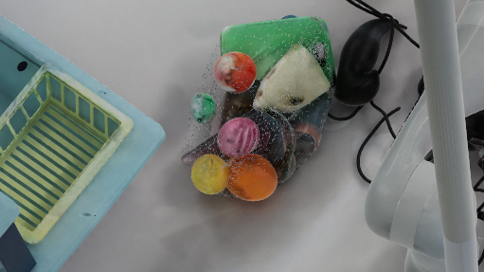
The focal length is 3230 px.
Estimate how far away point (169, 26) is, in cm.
380.8
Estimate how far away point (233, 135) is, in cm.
365.4
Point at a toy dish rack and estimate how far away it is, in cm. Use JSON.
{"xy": [28, 234], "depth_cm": 361.0}
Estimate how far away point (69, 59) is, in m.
3.804
